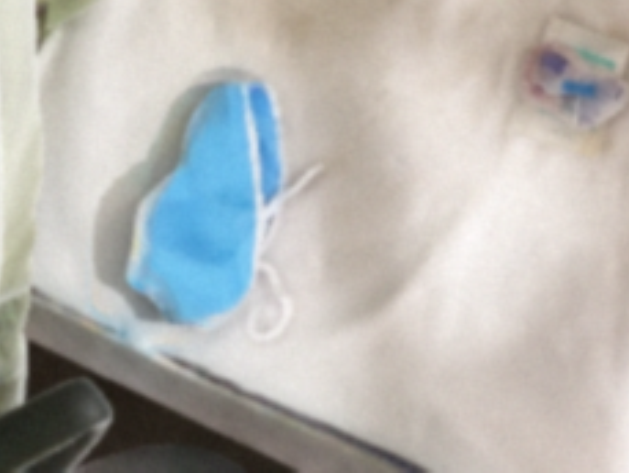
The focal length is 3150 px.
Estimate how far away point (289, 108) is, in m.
2.745
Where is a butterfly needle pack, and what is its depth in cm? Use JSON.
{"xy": [575, 89], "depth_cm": 274.6}
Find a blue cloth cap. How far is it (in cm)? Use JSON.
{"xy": [204, 284], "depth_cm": 266.2}
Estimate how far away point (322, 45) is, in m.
2.762
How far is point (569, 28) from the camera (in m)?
2.768
